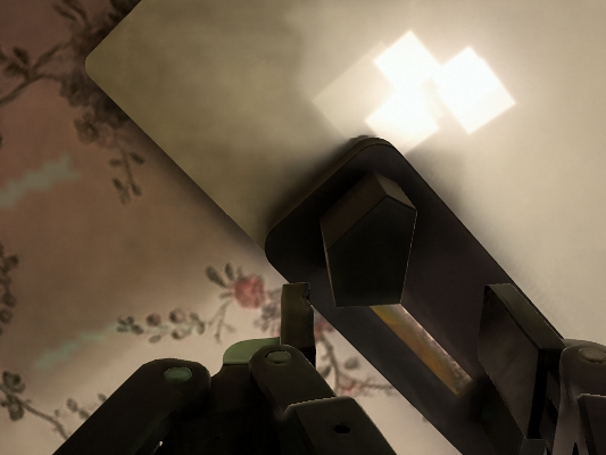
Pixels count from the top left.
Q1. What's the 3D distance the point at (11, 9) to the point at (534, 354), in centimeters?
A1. 21 cm

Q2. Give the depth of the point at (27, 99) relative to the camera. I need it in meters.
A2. 0.24 m

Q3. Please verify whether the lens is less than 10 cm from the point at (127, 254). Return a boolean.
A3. false

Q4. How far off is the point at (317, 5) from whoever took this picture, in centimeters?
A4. 22 cm

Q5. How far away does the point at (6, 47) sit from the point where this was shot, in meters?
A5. 0.24 m

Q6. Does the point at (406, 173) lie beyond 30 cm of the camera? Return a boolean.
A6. false

